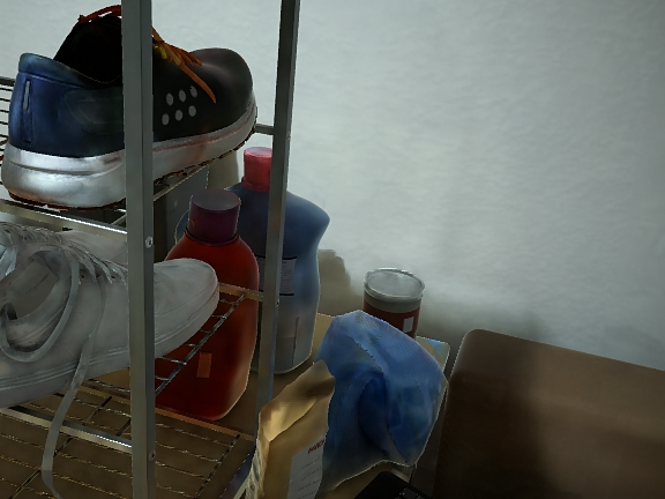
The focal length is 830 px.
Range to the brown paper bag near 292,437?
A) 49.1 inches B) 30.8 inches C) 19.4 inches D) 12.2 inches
B) 30.8 inches
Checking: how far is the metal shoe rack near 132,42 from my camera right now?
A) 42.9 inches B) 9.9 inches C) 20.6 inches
C) 20.6 inches
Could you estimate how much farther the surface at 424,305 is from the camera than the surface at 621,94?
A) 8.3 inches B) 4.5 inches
A) 8.3 inches
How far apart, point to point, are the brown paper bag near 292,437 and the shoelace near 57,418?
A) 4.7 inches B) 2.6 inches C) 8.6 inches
C) 8.6 inches
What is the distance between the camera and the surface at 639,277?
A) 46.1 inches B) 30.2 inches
A) 46.1 inches
